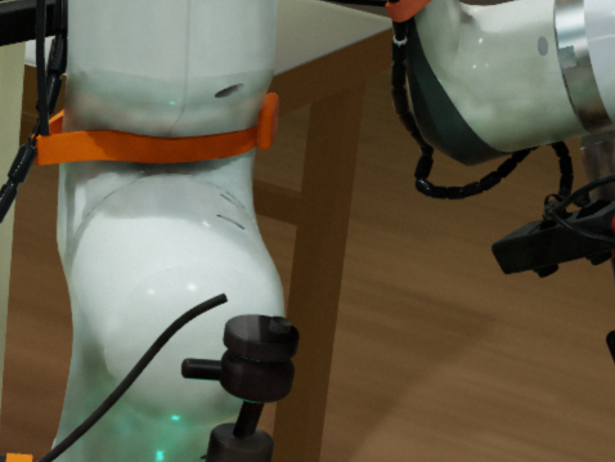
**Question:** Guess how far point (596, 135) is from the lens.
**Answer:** 1.66 metres

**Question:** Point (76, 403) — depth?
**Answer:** 1.33 metres

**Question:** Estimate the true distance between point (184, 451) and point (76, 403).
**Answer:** 0.06 metres

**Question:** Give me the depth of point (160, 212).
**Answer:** 1.30 metres

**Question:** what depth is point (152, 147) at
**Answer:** 1.35 metres

